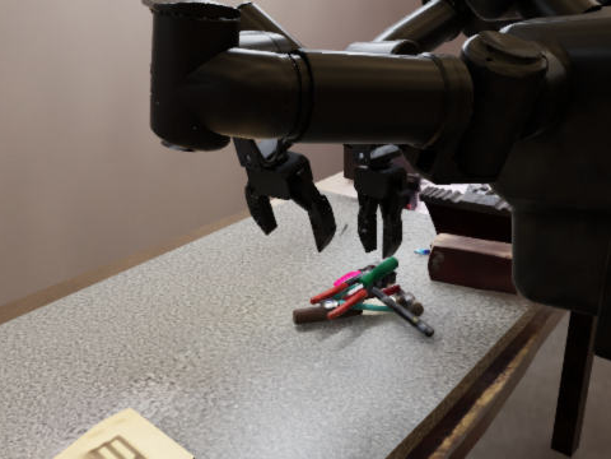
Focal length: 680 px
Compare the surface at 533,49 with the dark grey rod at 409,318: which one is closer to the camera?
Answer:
The surface at 533,49
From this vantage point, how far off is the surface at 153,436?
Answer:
About 35.9 inches
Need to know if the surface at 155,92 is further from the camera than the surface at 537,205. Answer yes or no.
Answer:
No
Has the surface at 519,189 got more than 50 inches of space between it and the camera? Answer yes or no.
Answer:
No
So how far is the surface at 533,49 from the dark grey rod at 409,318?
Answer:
About 24.2 inches
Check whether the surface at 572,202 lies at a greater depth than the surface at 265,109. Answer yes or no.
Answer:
Yes
